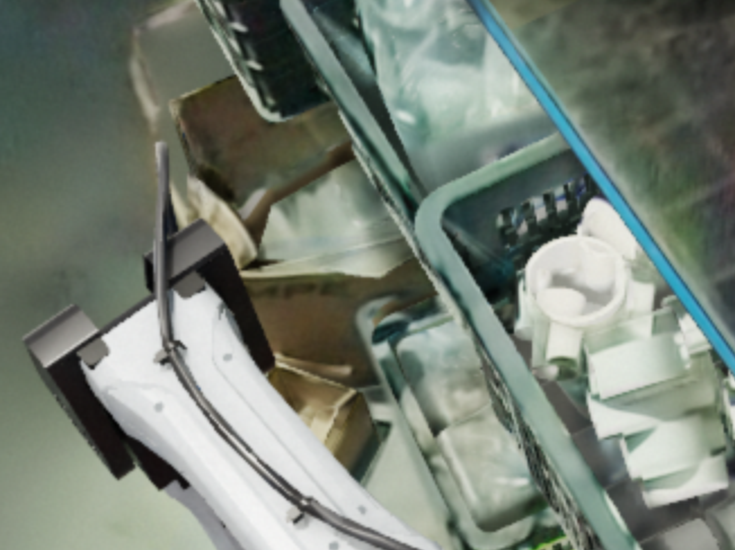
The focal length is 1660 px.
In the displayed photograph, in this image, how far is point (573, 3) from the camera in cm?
99.7

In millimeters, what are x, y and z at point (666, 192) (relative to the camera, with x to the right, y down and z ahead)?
(164, -45, 905)

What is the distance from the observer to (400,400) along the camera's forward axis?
1.70 m

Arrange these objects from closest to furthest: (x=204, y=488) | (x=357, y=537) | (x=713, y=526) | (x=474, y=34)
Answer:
(x=357, y=537) → (x=204, y=488) → (x=713, y=526) → (x=474, y=34)

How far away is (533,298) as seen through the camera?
1120 millimetres

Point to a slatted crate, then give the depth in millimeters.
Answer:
[479,249], 1191 millimeters

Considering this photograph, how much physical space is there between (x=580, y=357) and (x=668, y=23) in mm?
248

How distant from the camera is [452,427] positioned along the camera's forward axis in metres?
1.67

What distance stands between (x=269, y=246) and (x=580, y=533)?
2.546 ft

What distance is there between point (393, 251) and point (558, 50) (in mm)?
792

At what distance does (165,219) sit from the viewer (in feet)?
2.32

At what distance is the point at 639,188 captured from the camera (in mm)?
910

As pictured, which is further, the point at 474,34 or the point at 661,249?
the point at 474,34

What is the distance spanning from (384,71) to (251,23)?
8.36 inches

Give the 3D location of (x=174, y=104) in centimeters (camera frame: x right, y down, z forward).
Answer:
(-22.0, -19.5, 192.7)

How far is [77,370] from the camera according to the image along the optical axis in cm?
69.5

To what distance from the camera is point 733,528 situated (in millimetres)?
1132

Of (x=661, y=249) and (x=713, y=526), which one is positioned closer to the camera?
(x=661, y=249)
